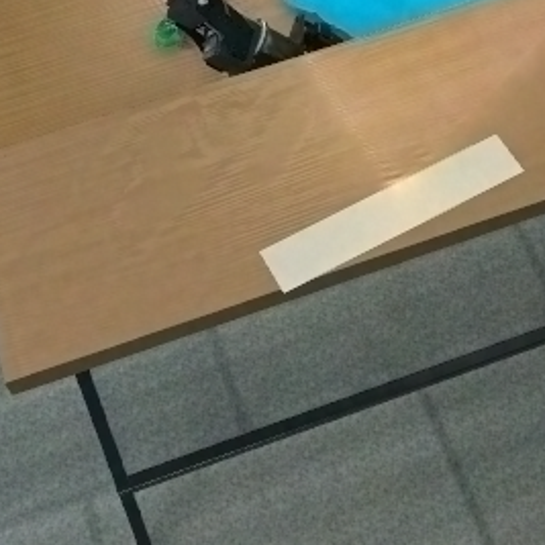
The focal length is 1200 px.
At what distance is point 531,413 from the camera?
1.747 m

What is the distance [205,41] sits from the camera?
41.10 inches

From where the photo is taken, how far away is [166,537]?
169.7 cm

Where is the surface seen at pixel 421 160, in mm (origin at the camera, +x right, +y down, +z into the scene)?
(119, -90, 957)

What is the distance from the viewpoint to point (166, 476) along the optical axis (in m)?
1.621

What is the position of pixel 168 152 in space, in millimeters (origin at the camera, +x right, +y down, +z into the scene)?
(-84, -98, 972)

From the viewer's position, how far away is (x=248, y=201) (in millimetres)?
949

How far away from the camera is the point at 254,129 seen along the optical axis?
3.206 feet

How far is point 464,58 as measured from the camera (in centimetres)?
99.8

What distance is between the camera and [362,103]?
3.227 feet

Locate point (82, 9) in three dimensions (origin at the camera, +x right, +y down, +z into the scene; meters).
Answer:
(-0.192, -0.266, 1.201)

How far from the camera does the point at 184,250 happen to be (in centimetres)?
93.2

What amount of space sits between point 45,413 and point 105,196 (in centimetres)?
88.9
